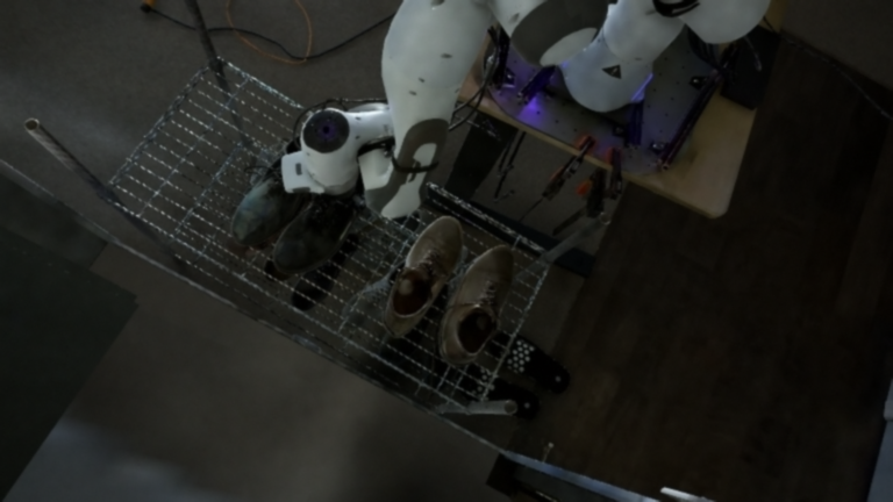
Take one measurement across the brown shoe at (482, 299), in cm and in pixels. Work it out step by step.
True size ≈ 28.3 cm
Edge pixels: (448, 363), (510, 247)
Size in the image = √((510 − 448)² + (363 − 247)²) = 132 px
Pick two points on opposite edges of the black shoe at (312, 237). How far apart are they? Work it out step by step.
True size ≈ 11.2 cm
Edge pixels: (293, 220), (333, 255)
Size in the image = √((333 − 293)² + (255 − 220)²) = 53 px
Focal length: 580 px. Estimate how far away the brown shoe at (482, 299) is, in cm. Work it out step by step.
Depth = focal length × true size ÷ size in the image = 580 × 28.3 ÷ 132 = 124.3 cm
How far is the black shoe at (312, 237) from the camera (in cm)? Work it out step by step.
Depth = focal length × true size ÷ size in the image = 580 × 11.2 ÷ 53 = 122.6 cm
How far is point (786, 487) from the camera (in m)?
1.901
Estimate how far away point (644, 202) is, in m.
2.077
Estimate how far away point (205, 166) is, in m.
1.855
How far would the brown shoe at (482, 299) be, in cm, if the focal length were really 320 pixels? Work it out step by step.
Depth = focal length × true size ÷ size in the image = 320 × 28.3 ÷ 132 = 68.6 cm
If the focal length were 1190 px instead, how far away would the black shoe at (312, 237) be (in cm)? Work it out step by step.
Depth = focal length × true size ÷ size in the image = 1190 × 11.2 ÷ 53 = 251.5 cm
